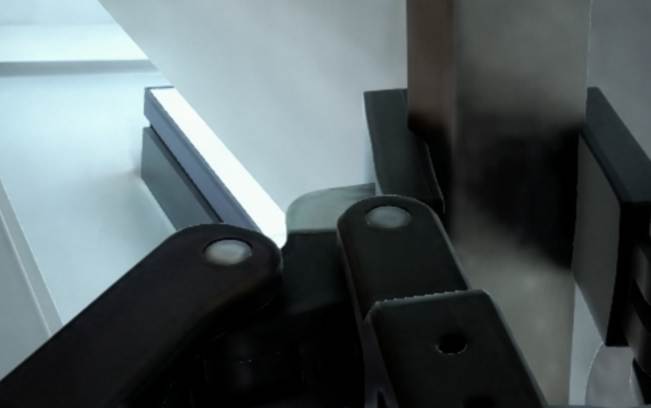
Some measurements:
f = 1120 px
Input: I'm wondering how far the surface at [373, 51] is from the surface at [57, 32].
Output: Around 0.814m.
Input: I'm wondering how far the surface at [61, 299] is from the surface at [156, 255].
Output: Around 0.572m.
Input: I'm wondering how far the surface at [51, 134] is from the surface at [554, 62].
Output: Around 0.785m.
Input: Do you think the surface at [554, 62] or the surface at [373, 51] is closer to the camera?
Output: The surface at [554, 62].
